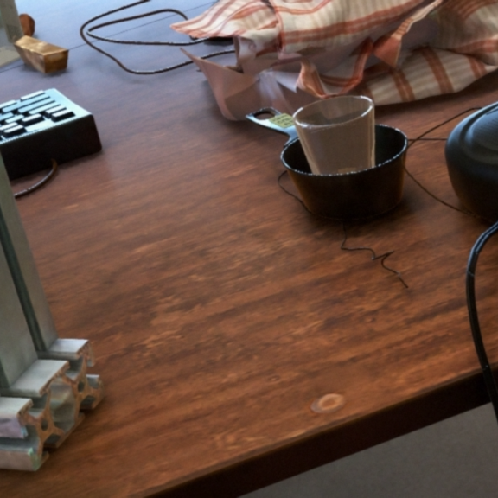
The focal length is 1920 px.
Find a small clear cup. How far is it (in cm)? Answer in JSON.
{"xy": [325, 138], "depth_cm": 122.9}
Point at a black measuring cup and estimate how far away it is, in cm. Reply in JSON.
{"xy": [334, 201], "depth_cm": 123.1}
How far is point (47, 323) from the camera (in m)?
1.086
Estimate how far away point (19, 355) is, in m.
1.063
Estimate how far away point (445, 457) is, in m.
2.459
